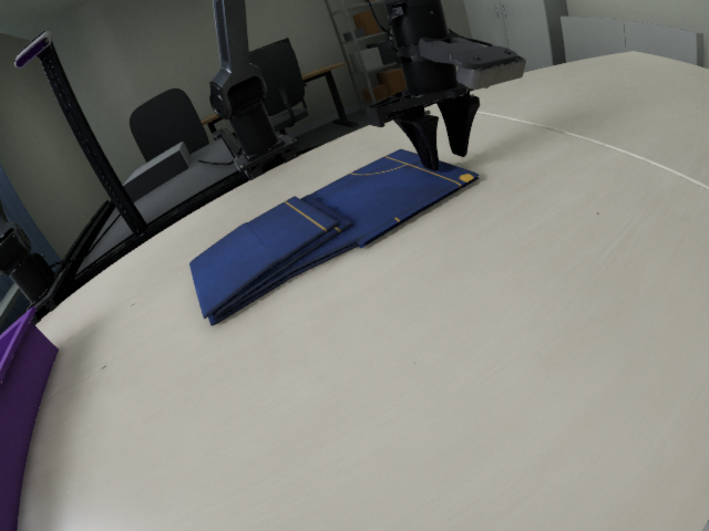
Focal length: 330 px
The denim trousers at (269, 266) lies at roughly two hundred ninety-three millimetres from the camera.
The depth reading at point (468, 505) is one hundred twenty-one millimetres.
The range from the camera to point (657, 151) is two hundred eighty millimetres.
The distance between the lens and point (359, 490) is one hundred forty-three millimetres.
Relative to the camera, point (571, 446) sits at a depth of one hundred twenty-three millimetres.
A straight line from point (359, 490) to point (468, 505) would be fifty-seven millimetres long.
